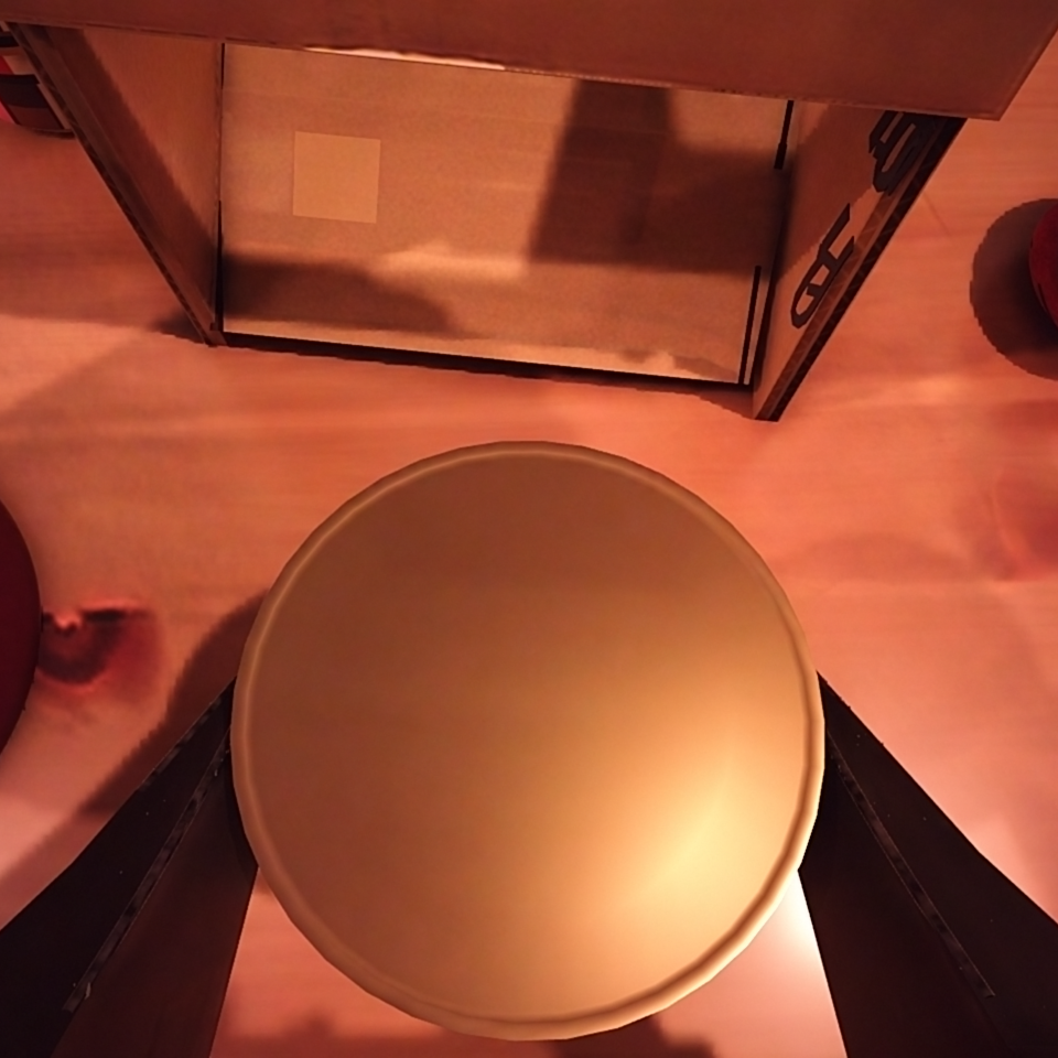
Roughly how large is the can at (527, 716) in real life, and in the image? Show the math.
Real span: about 6.8 cm
Endpoints: (527, 440), (527, 1040)
Span in the image = 1040 - 440 = 600 px
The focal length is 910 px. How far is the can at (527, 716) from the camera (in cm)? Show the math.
Depth = focal length * real span / span in the image = 910 * 6.8 / 600 = 10.3 cm
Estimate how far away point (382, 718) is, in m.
0.10
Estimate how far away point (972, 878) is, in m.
0.09
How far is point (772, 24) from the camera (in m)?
0.12
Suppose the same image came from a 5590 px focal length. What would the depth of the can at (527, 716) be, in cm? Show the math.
Depth = focal length * real span / span in the image = 5590 * 6.8 / 600 = 63.4 cm
